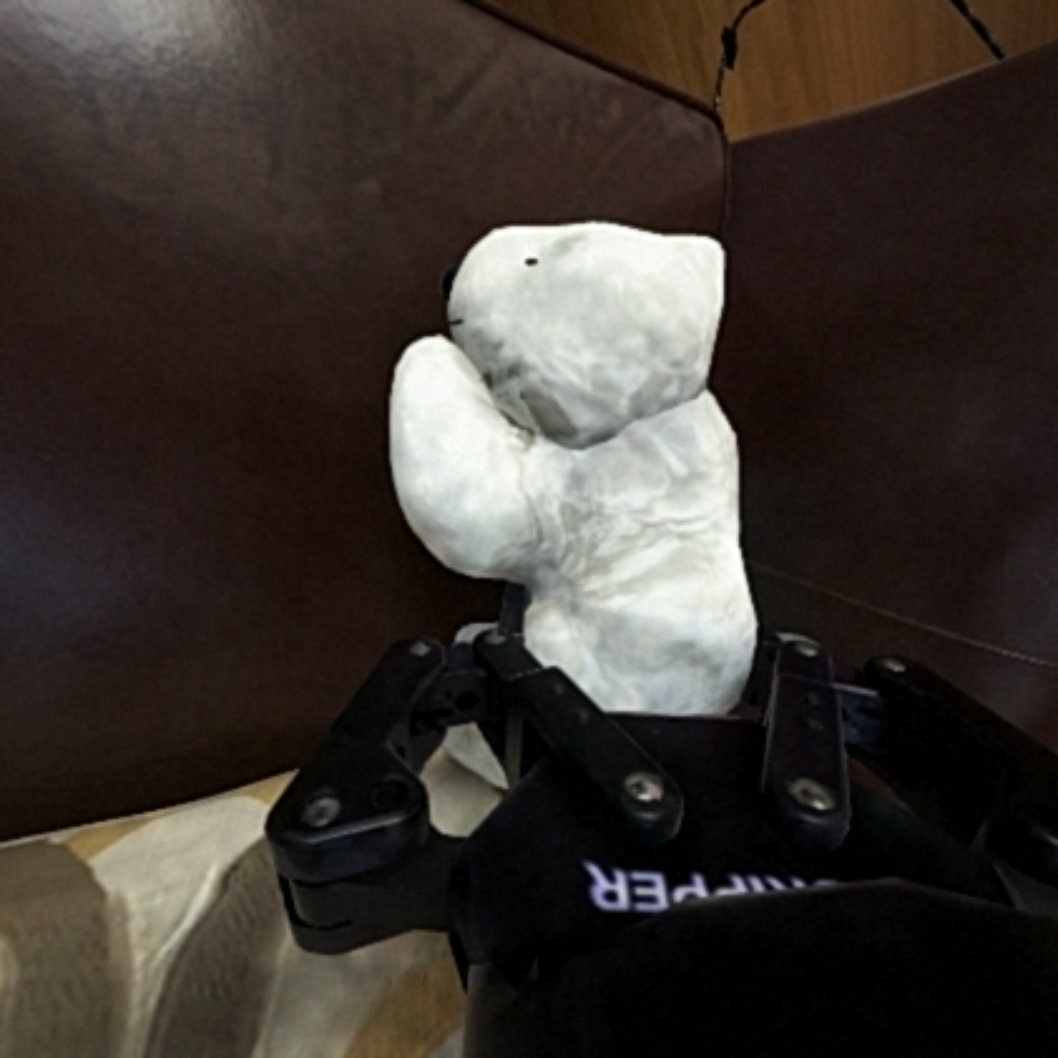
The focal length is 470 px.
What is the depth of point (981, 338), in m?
0.188
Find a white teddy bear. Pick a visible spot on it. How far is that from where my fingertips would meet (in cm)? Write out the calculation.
Where the fingertips would meet: at (620, 604), depth: about 17.3 cm
White teddy bear: at (561, 405), depth: about 12.4 cm
Forward = object depth - fingertip depth = 12.4 - 17.3 = -4.9 cm
Right of the fingertips: about -2.3 cm
Down from the fingertips: about -5.4 cm
Straight-line distance = sqrt(forward^2 + right^2 + down^2) = sqrt((-4.9)^2 + (-2.3)^2 + (-5.4)^2) = 7.6 cm
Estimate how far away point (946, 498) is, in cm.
20.6
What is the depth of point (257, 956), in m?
0.127
